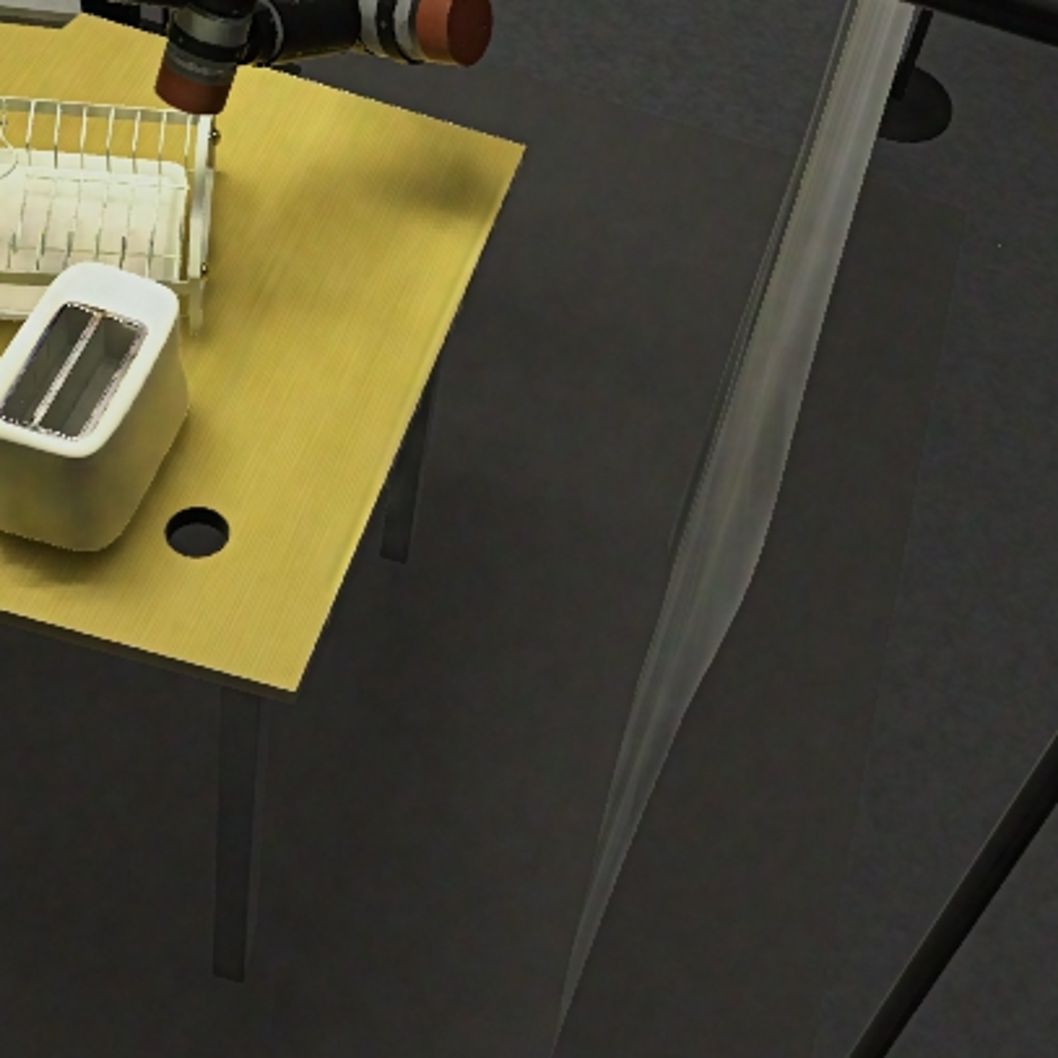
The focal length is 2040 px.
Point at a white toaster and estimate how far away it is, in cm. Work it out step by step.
Pixel: (76, 477)
Edges: (17, 535), (145, 278)
Span in the image = sqrt((145 - 17)^2 + (535 - 278)^2) = 287 px
Actual span ≈ 27.1 cm
Distance = focal length * actual span / span in the image = 2040 * 27.1 / 287 = 192.6 cm
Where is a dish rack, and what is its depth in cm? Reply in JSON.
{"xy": [191, 287], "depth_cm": 208.4}
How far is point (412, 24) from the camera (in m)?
2.11
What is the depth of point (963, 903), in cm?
133.6
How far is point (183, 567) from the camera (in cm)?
196.8
